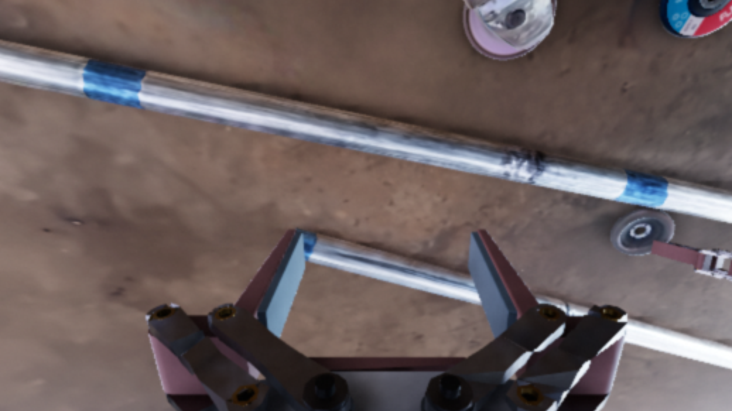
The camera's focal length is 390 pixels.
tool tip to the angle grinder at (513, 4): 25.4 centimeters
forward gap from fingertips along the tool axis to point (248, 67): 29.2 centimeters
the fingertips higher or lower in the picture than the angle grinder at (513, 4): lower
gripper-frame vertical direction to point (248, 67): up
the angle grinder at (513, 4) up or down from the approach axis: up
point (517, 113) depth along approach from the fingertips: 31.4 centimeters
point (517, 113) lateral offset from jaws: 16.6 centimeters to the right
